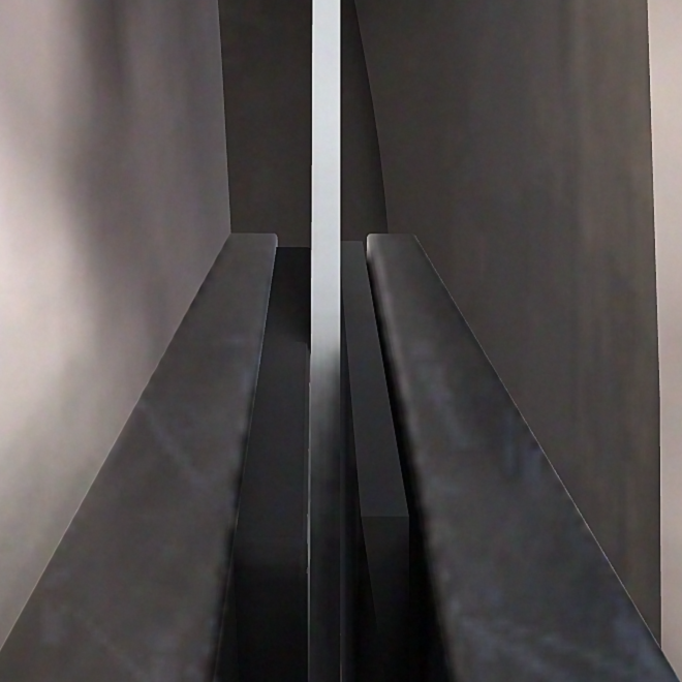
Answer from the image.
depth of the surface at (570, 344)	0.114 metres
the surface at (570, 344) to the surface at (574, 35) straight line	0.040 metres
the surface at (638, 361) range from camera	0.068 metres
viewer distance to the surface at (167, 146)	0.110 metres
